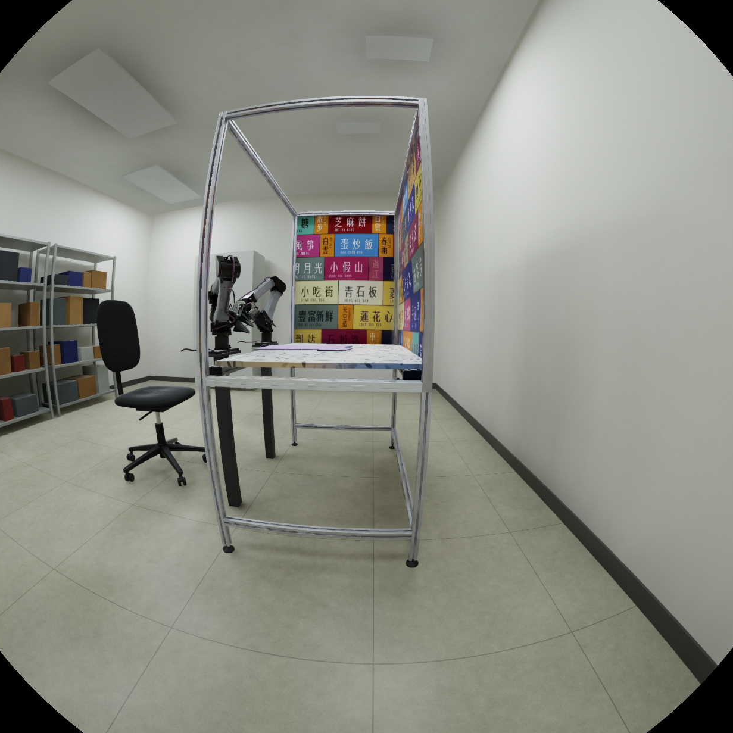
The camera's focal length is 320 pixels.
Distance of the spot at [613, 281] from the lens, in inches? No need to be exact.
=> about 37 inches
how far the spot at [512, 660] from the spot at [540, 552]
Use inches. No need to be exact.
=> about 22 inches
How far does the spot at [568, 596] lie from the point of view of this shot, in inches? No need to be exact.
=> about 29 inches
Give me the depth of the spot at [540, 552]. Use inches. No need to be exact.
=> about 40 inches
Which has more distance from the camera: the spot at [104, 336] or the spot at [512, 660]?
=> the spot at [104, 336]
From where this photo was taken, how far away is the spot at [367, 303], in inches? No need to be exact.
=> about 84 inches
Checking: how far is the spot at [384, 631] from my camera right now, in inches? No need to be exact.
=> about 28 inches
